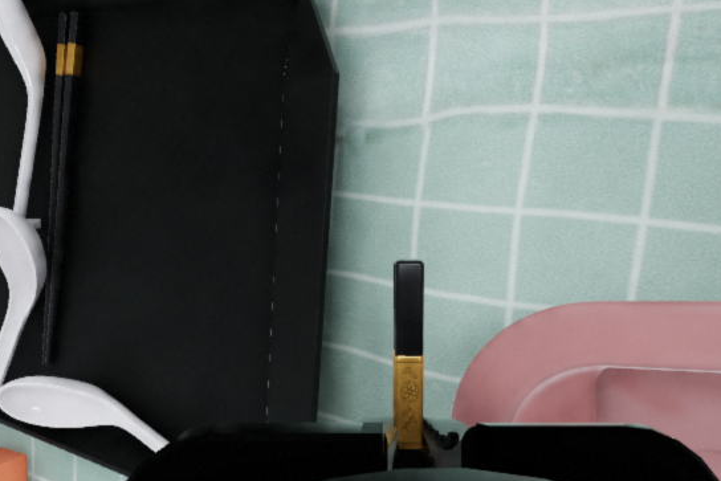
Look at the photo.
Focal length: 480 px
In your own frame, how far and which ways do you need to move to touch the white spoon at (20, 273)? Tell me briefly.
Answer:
25.8 cm left, 5.1 cm up and 21.3 cm forward, relative to the hand.
